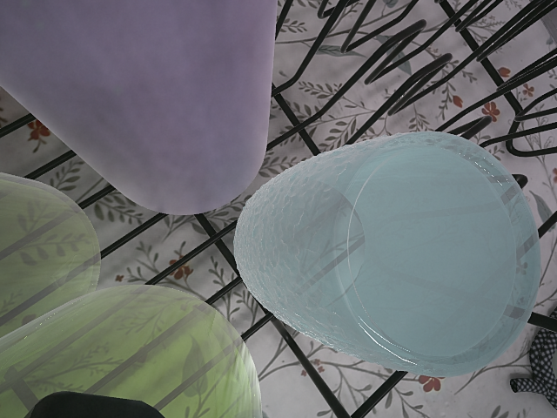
- Is the surface at (491, 12) in front of the black dish rack located at (423, 75), as seen from the camera?
A: No
B: Yes
- A
- How far is the teal clear cup located at (352, 268) from where the picture was taken?
A: 0.10 m
B: 0.06 m
- B
- Say how far the surface at (102, 148) is from the surface at (89, 0).
A: 0.01 m
B: 0.02 m
C: 0.04 m
- C
- Depth to the surface at (553, 402), please.
A: 0.20 m
B: 0.28 m
- A
- Estimate how far from the lens the surface at (252, 351) is.
A: 0.17 m
B: 0.12 m
- A
- Please report the distance between the lens and the surface at (102, 148).
A: 0.07 m
B: 0.13 m
- A
- Depth of the surface at (29, 116) from the viewer?
A: 0.43 m
B: 0.24 m
C: 0.14 m
D: 0.08 m
- C
